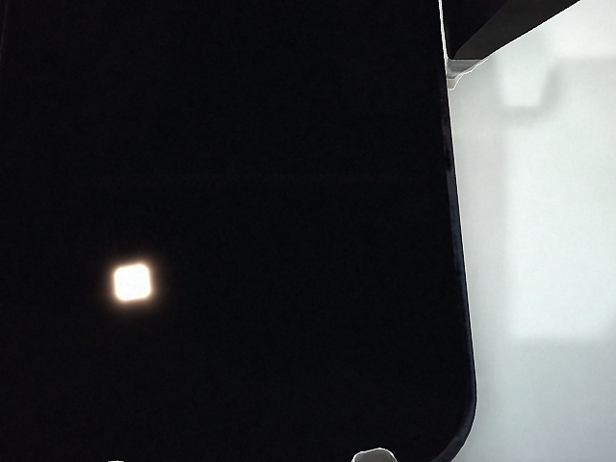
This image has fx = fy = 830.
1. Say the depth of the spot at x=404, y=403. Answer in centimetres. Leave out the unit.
12.8
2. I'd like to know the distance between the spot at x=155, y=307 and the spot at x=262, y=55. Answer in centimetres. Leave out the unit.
5.0
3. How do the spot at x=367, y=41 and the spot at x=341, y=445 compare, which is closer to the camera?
spot at x=341, y=445
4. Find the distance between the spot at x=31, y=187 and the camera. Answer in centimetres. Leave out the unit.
14.2
